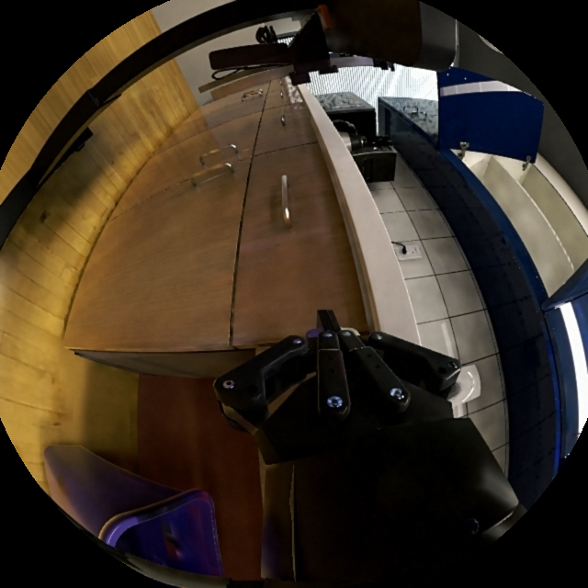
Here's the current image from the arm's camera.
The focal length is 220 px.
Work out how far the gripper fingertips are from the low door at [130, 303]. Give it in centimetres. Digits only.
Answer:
35.4
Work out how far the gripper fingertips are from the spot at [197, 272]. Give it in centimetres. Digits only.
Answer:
22.6
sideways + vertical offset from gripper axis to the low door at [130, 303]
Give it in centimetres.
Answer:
left: 31.7, then down: 4.5
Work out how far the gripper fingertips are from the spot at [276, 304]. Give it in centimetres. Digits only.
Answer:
9.7
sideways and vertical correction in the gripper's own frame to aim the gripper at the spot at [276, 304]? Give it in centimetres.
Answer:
left: 4.3, then down: 1.9
